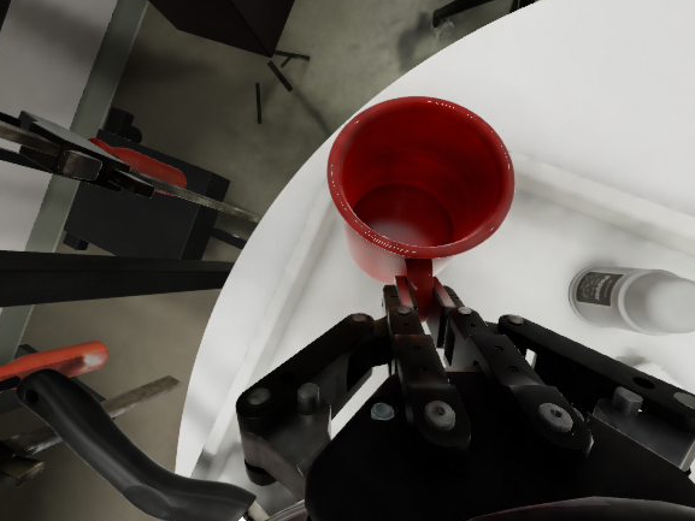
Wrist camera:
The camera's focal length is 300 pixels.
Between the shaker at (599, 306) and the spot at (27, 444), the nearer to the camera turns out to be the shaker at (599, 306).
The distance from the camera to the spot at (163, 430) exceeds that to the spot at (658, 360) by 0.96 m.
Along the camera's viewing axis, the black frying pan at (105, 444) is 0.22 m out.
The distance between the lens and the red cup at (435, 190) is 0.22 m.
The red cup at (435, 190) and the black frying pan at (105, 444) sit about 0.29 m from each other.
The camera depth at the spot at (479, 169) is 0.17 m.
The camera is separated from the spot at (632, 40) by 0.22 m.
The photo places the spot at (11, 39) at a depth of 0.97 m.
